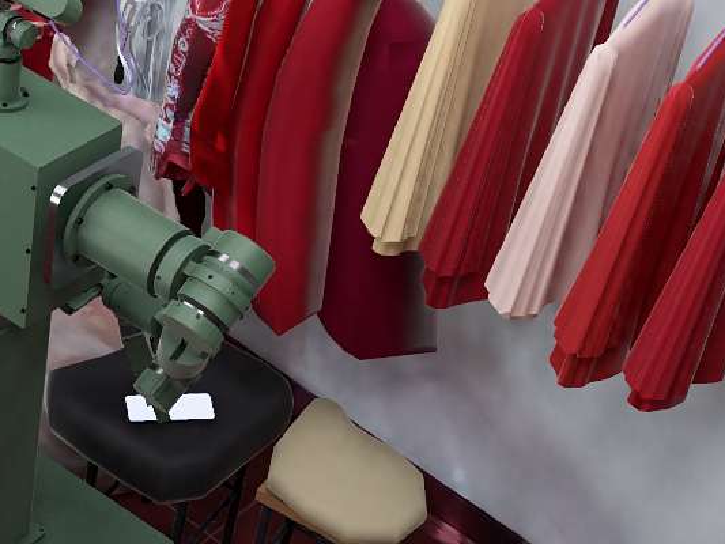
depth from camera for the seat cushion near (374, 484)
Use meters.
Roughly 2.89m from the viewpoint.
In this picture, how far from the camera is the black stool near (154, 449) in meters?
Estimated at 2.85m.
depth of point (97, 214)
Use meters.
2.19m.
